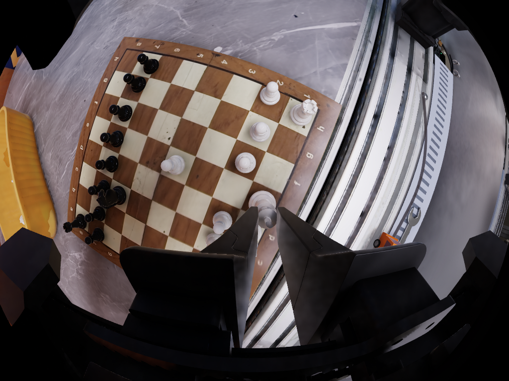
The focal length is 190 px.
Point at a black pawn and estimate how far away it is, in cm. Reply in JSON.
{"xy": [122, 113], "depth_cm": 13.3}
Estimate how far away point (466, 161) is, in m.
0.174
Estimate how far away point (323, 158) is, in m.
0.191
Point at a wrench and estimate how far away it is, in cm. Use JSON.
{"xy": [405, 234], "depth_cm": 17.4}
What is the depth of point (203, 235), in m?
0.160
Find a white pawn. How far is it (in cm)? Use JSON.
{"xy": [241, 163], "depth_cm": 12.8}
